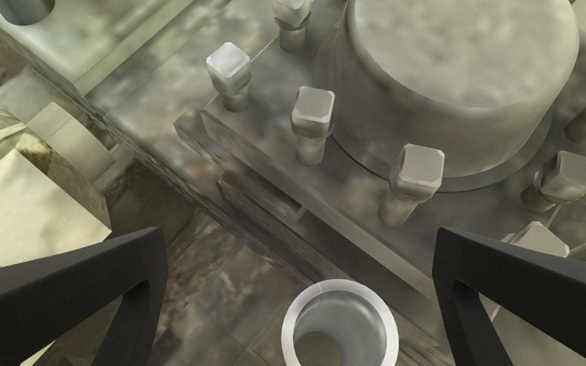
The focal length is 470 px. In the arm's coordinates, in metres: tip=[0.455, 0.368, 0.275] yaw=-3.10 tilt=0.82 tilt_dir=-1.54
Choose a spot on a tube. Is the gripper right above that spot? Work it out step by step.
Tube: at (356, 302)
Spot straight below the gripper: (293, 334)
Offset right in the image ≈ 0.026 m
Offset up in the image ≈ -0.001 m
Image right, in the arm's axes = (cos(yaw), sin(yaw)) = (cos(-3.10), sin(-3.10)) = (-0.999, -0.042)
Image up, in the arm's axes = (-sin(yaw), cos(yaw)) = (0.042, -0.999)
Move = offset right · image right + offset up · image up = 0.026 · (-0.999, -0.042) + (-0.001) · (0.042, -0.999) = (-0.026, 0.000) m
New position = tip + move = (0.455, 0.368) + (-0.026, 0.000) = (0.429, 0.368) m
Distance to move = √((-0.026)² + 0.000²) = 0.026 m
Lined up (within 0.02 m)? 0.026 ≥ 0.02, so no
